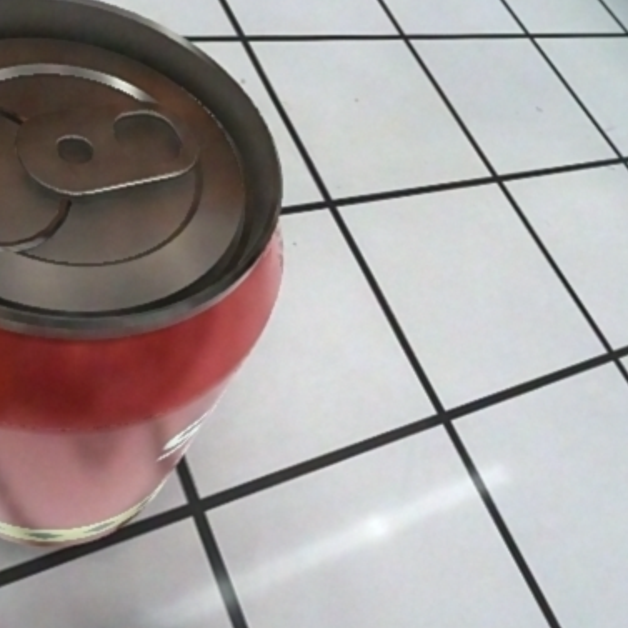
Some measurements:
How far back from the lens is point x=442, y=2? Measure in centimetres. 37.3 centimetres
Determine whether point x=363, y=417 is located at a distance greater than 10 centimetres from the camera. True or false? true
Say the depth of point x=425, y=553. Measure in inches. 7.4 inches
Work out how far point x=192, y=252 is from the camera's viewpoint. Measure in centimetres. 7.3 centimetres
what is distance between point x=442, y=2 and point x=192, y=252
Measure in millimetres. 358 millimetres
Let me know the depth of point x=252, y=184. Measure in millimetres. 86 millimetres
